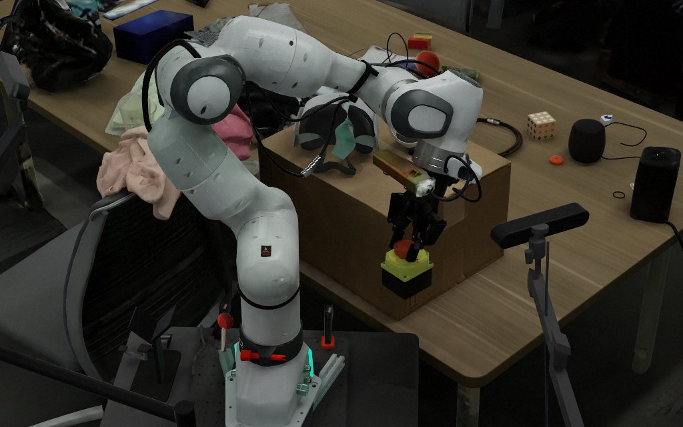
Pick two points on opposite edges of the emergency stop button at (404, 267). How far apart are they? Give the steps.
Physical size ≈ 10.6 cm
Edges: (386, 254), (429, 286)
Size in pixels = sqrt((429 - 386)^2 + (286 - 254)^2) = 54 px
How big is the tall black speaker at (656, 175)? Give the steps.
Physical size ≈ 18.4 cm
Edges: (647, 221), (662, 146)
Size in pixels = sqrt((662 - 647)^2 + (221 - 146)^2) = 76 px
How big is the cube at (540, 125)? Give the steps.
Physical size ≈ 7.7 cm
Edges: (538, 112), (543, 139)
Size in pixels = sqrt((543 - 538)^2 + (139 - 112)^2) = 27 px
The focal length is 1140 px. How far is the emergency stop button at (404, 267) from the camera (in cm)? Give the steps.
Depth = focal length * physical size / size in pixels = 1140 * 10.6 / 54 = 223.8 cm
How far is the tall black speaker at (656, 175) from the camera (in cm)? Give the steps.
Depth = focal length * physical size / size in pixels = 1140 * 18.4 / 76 = 276.0 cm
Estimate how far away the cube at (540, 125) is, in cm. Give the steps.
Depth = focal length * physical size / size in pixels = 1140 * 7.7 / 27 = 325.1 cm
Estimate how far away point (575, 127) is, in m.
2.966
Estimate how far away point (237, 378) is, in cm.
209.7
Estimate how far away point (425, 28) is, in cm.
371.1
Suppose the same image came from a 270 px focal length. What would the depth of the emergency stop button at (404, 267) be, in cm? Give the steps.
Depth = focal length * physical size / size in pixels = 270 * 10.6 / 54 = 53.0 cm
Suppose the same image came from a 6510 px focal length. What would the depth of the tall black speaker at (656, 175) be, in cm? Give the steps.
Depth = focal length * physical size / size in pixels = 6510 * 18.4 / 76 = 1576.1 cm
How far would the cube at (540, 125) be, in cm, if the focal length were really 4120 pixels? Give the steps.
Depth = focal length * physical size / size in pixels = 4120 * 7.7 / 27 = 1175.0 cm
